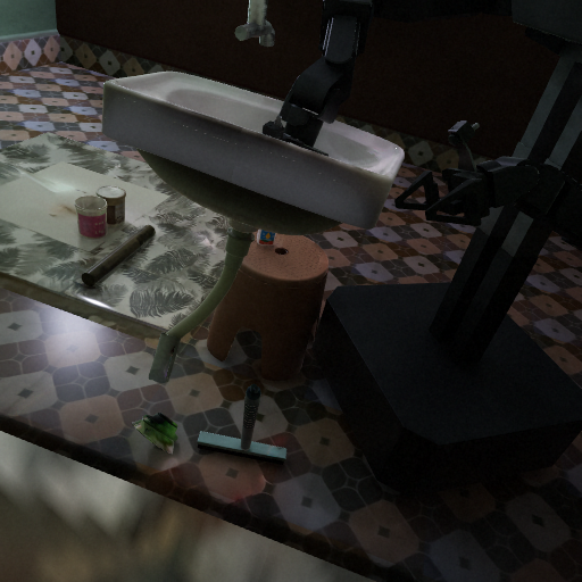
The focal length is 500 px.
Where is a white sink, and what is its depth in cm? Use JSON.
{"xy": [281, 185], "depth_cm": 70.8}
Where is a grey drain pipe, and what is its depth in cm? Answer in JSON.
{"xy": [168, 349], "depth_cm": 97.9}
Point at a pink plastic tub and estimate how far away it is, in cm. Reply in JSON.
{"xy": [85, 214], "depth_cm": 184.8}
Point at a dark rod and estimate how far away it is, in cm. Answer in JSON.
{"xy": [129, 247], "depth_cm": 184.2}
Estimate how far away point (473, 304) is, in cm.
130.1
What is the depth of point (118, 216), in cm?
200.1
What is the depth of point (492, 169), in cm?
75.5
